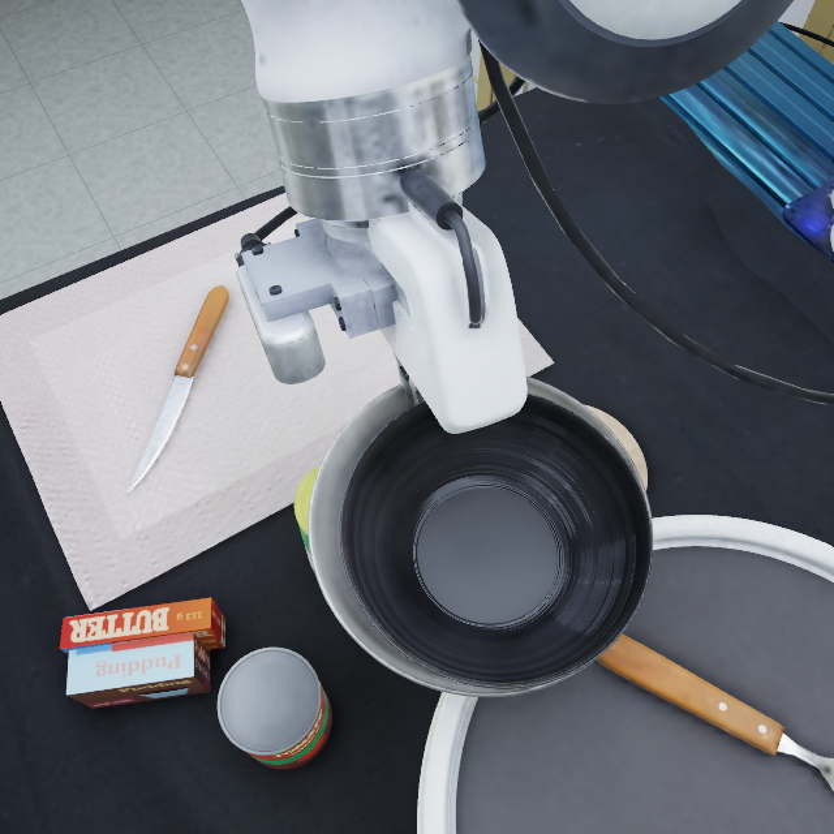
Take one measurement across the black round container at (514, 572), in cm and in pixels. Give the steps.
True span ~ 14.1 cm
Edges: (341, 554), (651, 530)
Apparent span = sqrt((651 - 341)**2 + (554 - 530)**2) = 311 px
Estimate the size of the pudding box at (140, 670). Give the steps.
True span ~ 9.3 cm
Edges: (66, 681), (209, 661)
Apparent span = sqrt((209 - 66)**2 + (681 - 661)**2) = 144 px
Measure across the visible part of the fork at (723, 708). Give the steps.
True span ~ 1.7 cm
Edges: (715, 725), (731, 695)
Apparent span = sqrt((731 - 715)**2 + (725 - 695)**2) = 34 px
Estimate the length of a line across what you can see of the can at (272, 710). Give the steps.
True span ~ 6.3 cm
Edges: (225, 734), (321, 686)
Apparent span = sqrt((321 - 225)**2 + (734 - 686)**2) = 107 px
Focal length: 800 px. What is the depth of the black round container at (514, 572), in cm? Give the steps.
Distance = focal length * true span / apparent span = 800 * 14.1 / 311 = 36.3 cm
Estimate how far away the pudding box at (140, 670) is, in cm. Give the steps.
Distance = focal length * true span / apparent span = 800 * 9.3 / 144 = 51.7 cm
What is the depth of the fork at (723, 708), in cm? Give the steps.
Distance = focal length * true span / apparent span = 800 * 1.7 / 34 = 40.0 cm
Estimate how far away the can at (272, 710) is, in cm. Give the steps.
Distance = focal length * true span / apparent span = 800 * 6.3 / 107 = 47.1 cm
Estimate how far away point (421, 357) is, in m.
0.32
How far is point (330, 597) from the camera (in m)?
0.37
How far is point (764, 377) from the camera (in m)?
0.41
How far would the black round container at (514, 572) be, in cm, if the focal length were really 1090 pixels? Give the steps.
Distance = focal length * true span / apparent span = 1090 * 14.1 / 311 = 49.4 cm
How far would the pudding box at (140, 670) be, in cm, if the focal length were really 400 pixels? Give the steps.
Distance = focal length * true span / apparent span = 400 * 9.3 / 144 = 25.8 cm
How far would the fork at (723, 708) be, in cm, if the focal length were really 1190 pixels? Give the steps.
Distance = focal length * true span / apparent span = 1190 * 1.7 / 34 = 59.5 cm
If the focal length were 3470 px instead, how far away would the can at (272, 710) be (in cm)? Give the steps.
Distance = focal length * true span / apparent span = 3470 * 6.3 / 107 = 204.3 cm
